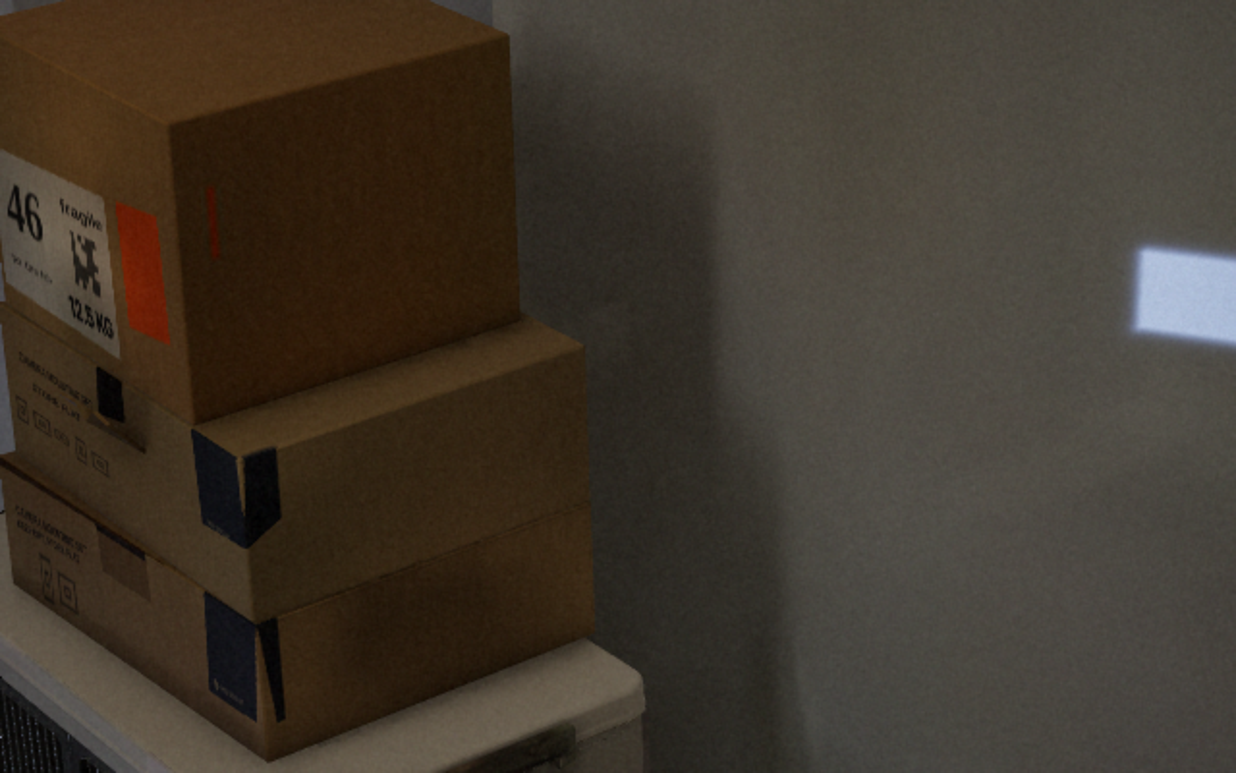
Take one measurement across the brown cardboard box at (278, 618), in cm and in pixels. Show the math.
Physical size ≈ 35.6 cm
Edges: (33, 597), (565, 643)
Apparent size = √((565 − 33)² + (643 − 597)²) = 534 px
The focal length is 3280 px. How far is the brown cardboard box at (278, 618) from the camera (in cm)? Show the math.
Distance = focal length × physical size / apparent size = 3280 × 35.6 / 534 = 218.7 cm
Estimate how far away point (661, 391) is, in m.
2.231
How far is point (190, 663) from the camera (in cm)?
201.2
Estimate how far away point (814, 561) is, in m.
2.155
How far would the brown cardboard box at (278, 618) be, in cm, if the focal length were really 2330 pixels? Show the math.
Distance = focal length × physical size / apparent size = 2330 × 35.6 / 534 = 155.3 cm
